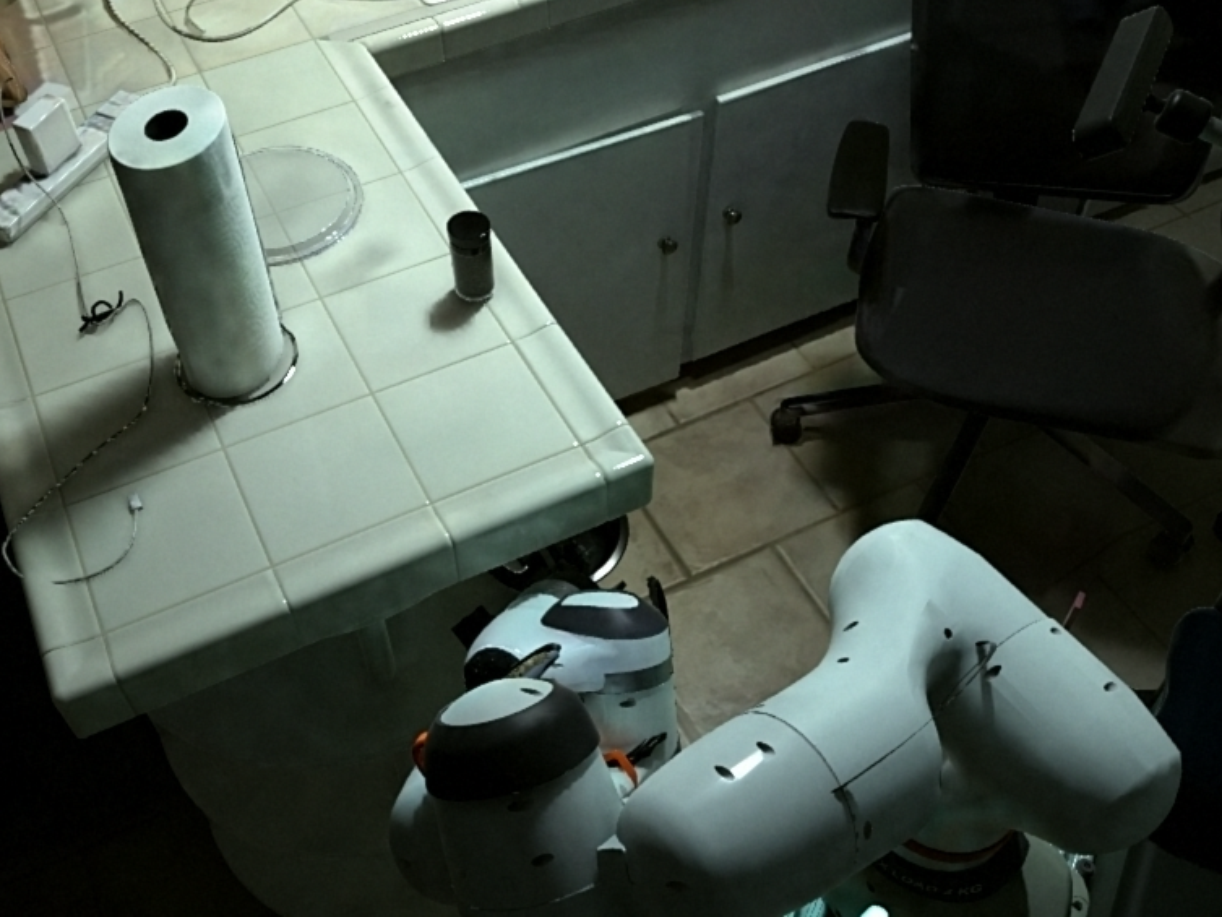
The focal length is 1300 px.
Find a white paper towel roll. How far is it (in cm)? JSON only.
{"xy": [195, 273], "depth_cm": 115.8}
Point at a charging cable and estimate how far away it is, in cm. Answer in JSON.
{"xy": [101, 318], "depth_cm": 135.6}
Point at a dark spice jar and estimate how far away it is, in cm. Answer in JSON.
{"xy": [482, 278], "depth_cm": 133.2}
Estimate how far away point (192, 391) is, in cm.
129.6
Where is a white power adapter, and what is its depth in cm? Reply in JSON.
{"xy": [59, 133], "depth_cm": 147.7}
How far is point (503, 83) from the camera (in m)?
1.798
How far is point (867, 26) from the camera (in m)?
2.030
